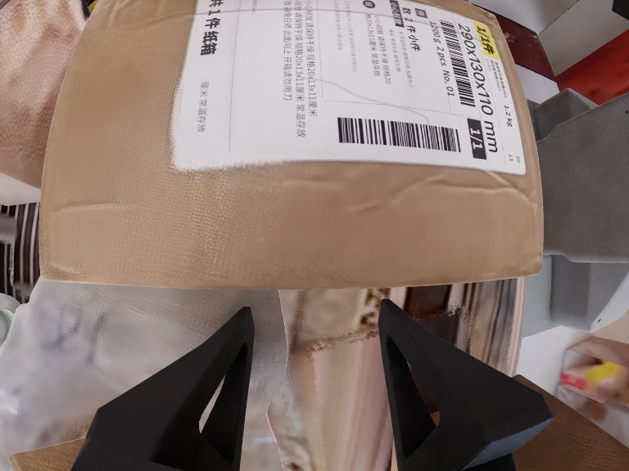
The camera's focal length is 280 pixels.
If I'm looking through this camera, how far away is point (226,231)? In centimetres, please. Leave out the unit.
7.7
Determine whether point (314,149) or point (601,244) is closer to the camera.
point (314,149)
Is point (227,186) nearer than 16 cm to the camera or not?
Yes.
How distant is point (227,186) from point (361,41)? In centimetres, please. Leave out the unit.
6.9
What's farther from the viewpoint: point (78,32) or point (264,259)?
point (78,32)
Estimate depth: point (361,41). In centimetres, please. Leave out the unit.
8.2
